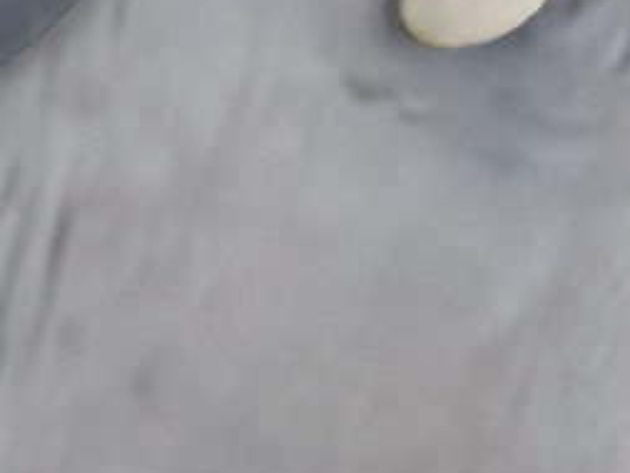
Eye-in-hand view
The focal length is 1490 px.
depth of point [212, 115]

That's 23.1 cm.

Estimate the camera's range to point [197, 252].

Roughly 23.7 cm.

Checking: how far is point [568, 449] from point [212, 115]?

Straight line: 8.1 cm.

